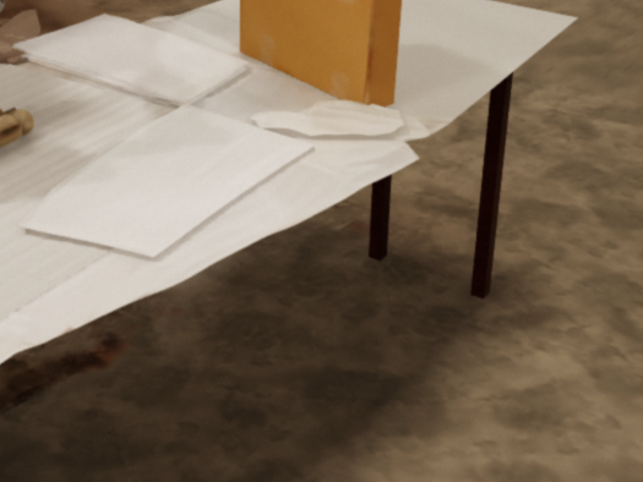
Query: Can you see whether the crumpled white sheet near <361, 114> or the spot at <22, 253> is farther from the camera?
A. the crumpled white sheet near <361, 114>
B. the spot at <22, 253>
Result: A. the crumpled white sheet near <361, 114>
Query: Give me the range from the camera to the white foam sheet near <139, 209>.
A. 6 feet
B. 3 feet
Result: A. 6 feet
Query: Depth estimate for the spot at <39, 152>, please.
A. 10 feet
B. 16 feet
C. 26 feet
D. 6 feet
Result: D. 6 feet
Query: Is the spot at <352, 26> at less than 14 feet from the camera?
A. Yes
B. No
Result: A. Yes
Query: Depth of the spot at <50, 39> from the viewer?
A. 56 feet
B. 15 feet
C. 29 feet
D. 8 feet
Result: D. 8 feet
